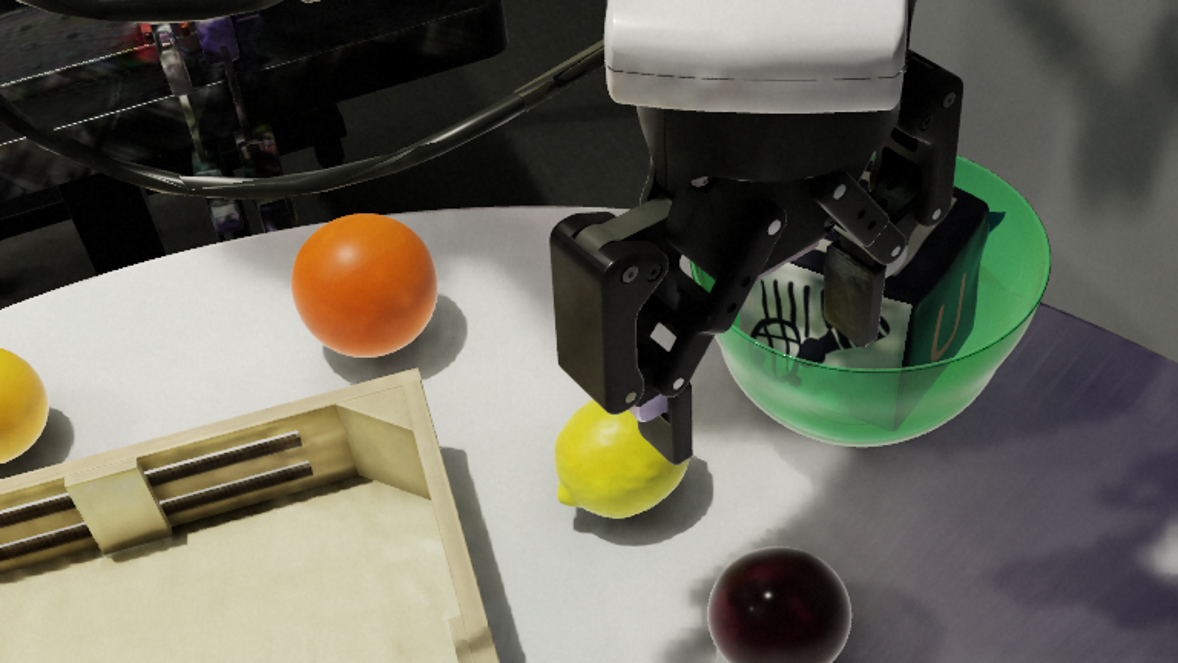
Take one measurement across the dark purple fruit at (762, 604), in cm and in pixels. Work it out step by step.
Physical size ≈ 5.4 cm
Endpoints: (708, 604), (851, 604)
Apparent size = 851 − 708 = 143 px
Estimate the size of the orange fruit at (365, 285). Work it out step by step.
Physical size ≈ 7.0 cm
Endpoints: (291, 285), (438, 285)
Apparent size = 438 − 291 = 147 px
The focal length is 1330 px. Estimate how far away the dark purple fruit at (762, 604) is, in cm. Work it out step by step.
Distance from the camera = focal length × physical size / apparent size = 1330 × 5.4 / 143 = 50.2 cm
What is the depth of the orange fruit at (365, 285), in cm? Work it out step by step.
Distance from the camera = focal length × physical size / apparent size = 1330 × 7.0 / 147 = 63.3 cm
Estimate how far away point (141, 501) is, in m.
0.576
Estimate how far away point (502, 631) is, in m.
0.549
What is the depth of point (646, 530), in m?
0.579
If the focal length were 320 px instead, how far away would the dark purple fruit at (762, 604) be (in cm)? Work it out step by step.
Distance from the camera = focal length × physical size / apparent size = 320 × 5.4 / 143 = 12.1 cm
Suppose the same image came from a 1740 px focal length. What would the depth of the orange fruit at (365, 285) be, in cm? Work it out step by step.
Distance from the camera = focal length × physical size / apparent size = 1740 × 7.0 / 147 = 82.9 cm
